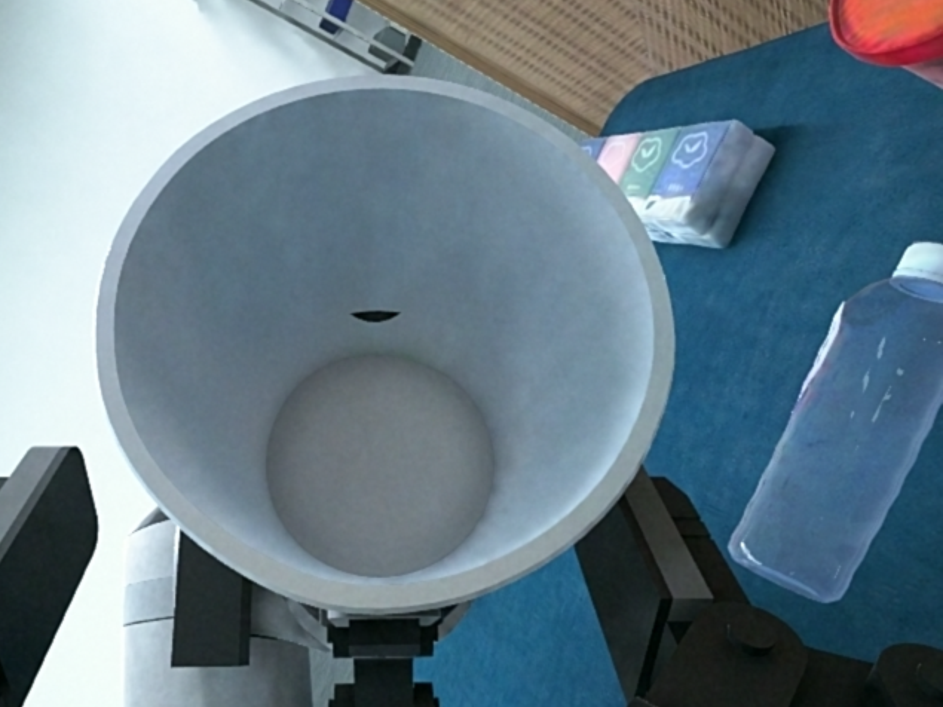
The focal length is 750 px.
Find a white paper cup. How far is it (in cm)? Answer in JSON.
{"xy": [311, 178], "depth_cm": 12.1}
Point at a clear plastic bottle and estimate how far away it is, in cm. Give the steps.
Location: (848, 495)
Edges: (782, 586), (926, 279)
Size in the image = √((926 − 782)² + (586 − 279)²) = 339 px
Actual size ≈ 15.9 cm
Distance = focal length × actual size / size in the image = 750 × 15.9 / 339 = 35.2 cm
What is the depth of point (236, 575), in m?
0.287
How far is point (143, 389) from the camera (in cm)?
10.2
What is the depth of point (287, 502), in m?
0.170
